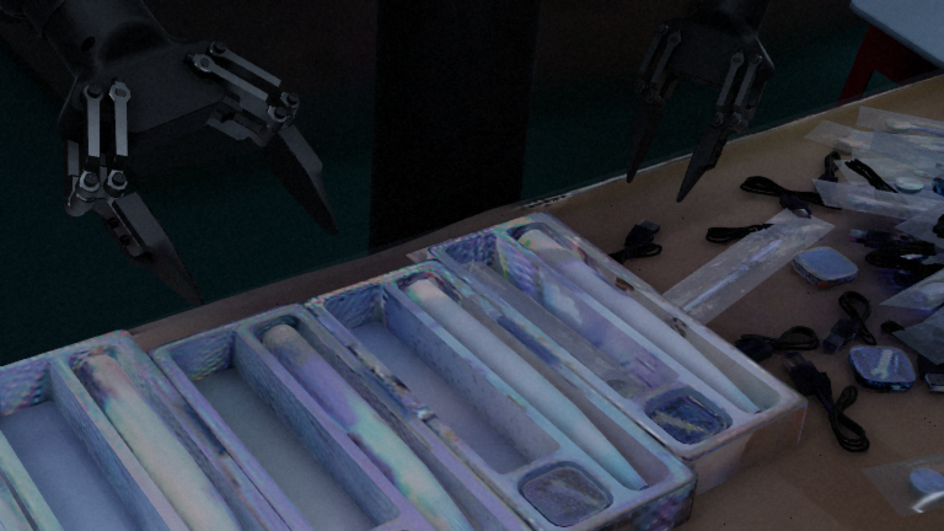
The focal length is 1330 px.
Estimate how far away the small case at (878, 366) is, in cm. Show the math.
Actual size ≈ 4.2 cm
Edges: (849, 365), (914, 369)
Apparent size = √((914 − 849)² + (369 − 365)²) = 65 px
Distance = focal length × actual size ÷ apparent size = 1330 × 4.2 ÷ 65 = 85.9 cm
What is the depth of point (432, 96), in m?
1.026
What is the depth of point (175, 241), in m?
2.395
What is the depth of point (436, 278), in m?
0.904
